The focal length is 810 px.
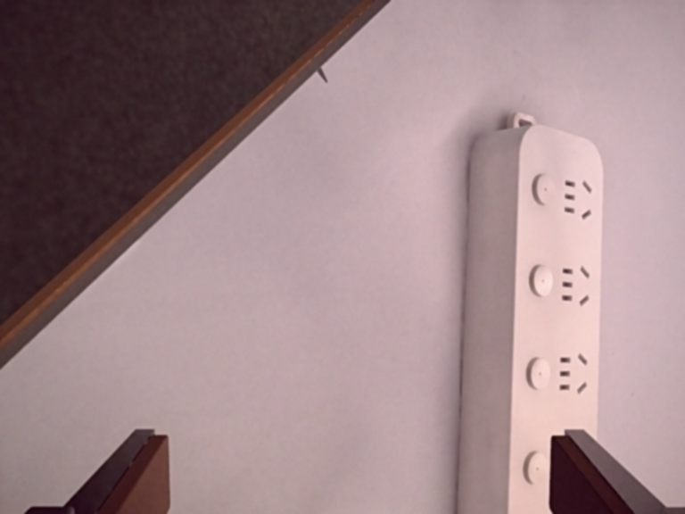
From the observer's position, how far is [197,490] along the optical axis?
0.288m

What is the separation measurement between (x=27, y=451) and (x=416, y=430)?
0.171m

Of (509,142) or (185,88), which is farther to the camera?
(185,88)

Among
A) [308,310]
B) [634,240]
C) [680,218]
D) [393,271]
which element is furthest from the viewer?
[680,218]

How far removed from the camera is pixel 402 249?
35.7 cm

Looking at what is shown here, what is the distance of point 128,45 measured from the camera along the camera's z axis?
0.969 metres

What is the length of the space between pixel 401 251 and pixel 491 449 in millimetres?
97

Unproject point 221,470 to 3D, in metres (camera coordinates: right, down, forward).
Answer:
(-0.044, 0.078, 0.295)

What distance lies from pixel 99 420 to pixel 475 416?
17.5 centimetres

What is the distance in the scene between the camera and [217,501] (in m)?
0.293

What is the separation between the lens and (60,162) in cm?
91.2

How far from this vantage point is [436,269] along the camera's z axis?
0.371 metres

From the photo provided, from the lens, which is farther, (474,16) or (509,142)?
(474,16)

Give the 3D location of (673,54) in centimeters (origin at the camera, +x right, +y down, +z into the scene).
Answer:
(21.2, -12.9, 51.7)

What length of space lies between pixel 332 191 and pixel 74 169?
66.6cm

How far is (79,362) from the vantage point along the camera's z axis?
262mm

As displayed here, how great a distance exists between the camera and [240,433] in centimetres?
30.1
